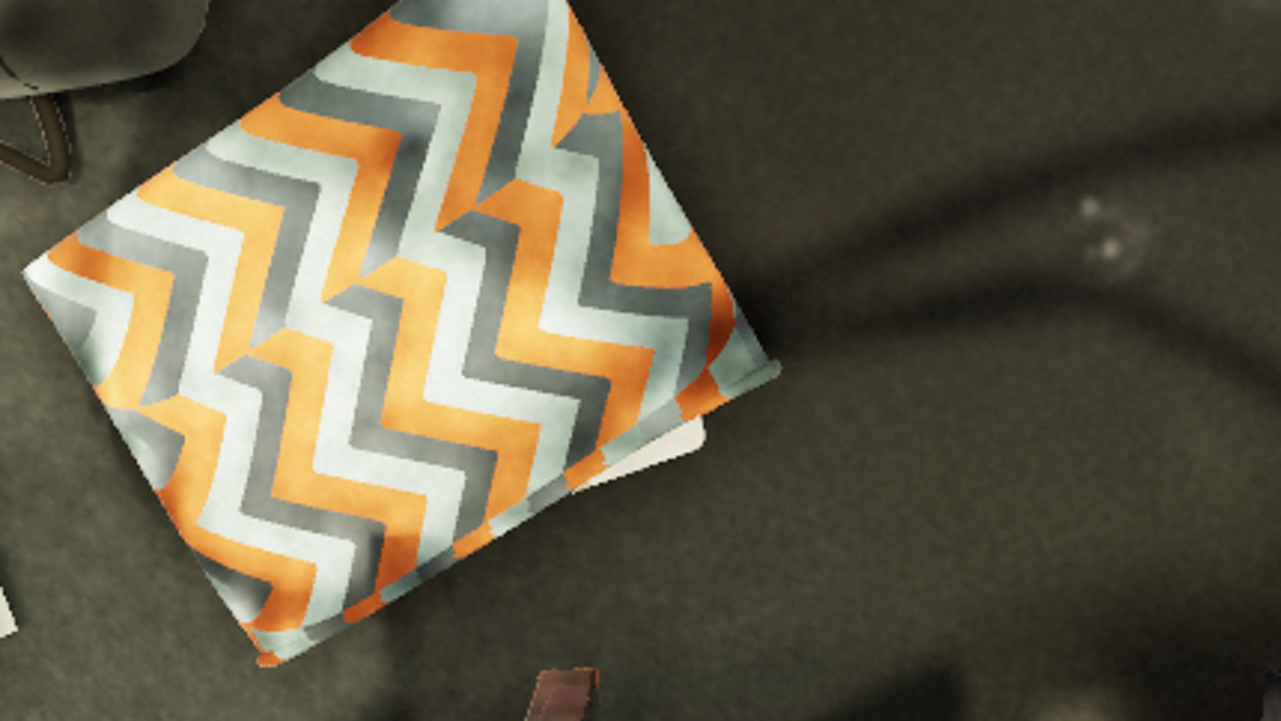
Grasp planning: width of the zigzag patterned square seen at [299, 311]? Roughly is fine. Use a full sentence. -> Width-wise, the zigzag patterned square seen at [299, 311] comes in at 4 inches.
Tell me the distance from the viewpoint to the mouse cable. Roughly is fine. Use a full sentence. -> The mouse cable appears at a camera distance of 8 inches.
